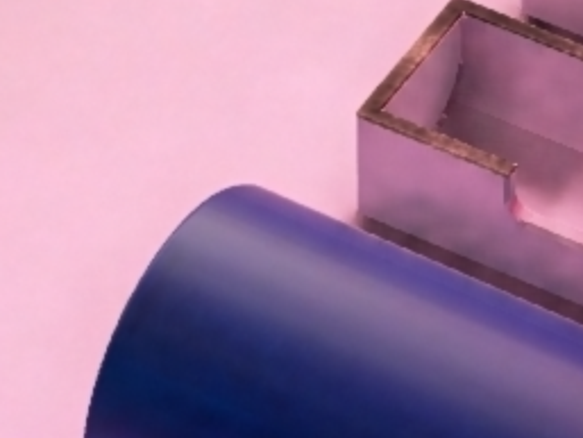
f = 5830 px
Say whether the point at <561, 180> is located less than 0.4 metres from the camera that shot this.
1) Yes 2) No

2

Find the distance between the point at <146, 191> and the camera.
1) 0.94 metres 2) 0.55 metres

2

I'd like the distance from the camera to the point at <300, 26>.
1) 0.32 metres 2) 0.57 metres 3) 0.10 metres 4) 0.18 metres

2

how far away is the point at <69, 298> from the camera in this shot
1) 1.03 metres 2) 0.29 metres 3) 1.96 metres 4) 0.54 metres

4

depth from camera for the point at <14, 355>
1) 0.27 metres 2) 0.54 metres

2

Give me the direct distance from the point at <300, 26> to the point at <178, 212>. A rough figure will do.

0.03 metres

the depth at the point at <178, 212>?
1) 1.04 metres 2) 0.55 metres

2

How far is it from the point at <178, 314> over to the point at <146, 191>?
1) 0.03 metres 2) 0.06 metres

2

